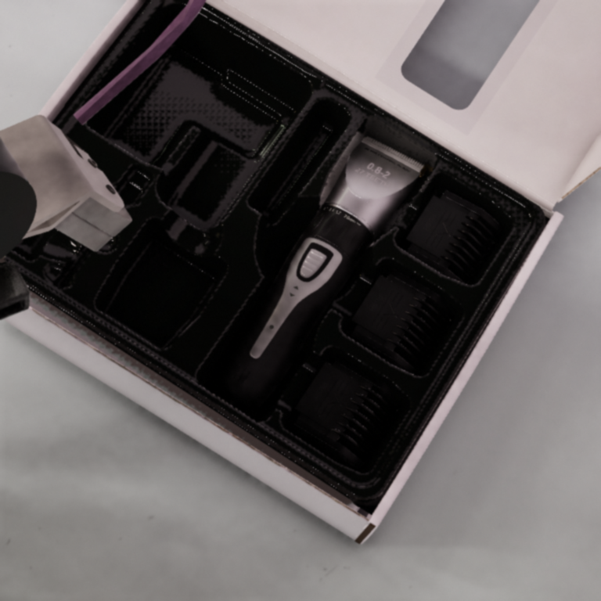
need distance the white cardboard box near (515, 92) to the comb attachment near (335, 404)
211 millimeters
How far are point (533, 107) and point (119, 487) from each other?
317 millimeters
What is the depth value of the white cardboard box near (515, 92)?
895 millimeters
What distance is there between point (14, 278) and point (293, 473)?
194 millimeters
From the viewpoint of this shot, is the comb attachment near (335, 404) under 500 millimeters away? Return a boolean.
false
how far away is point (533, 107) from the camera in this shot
893 millimeters
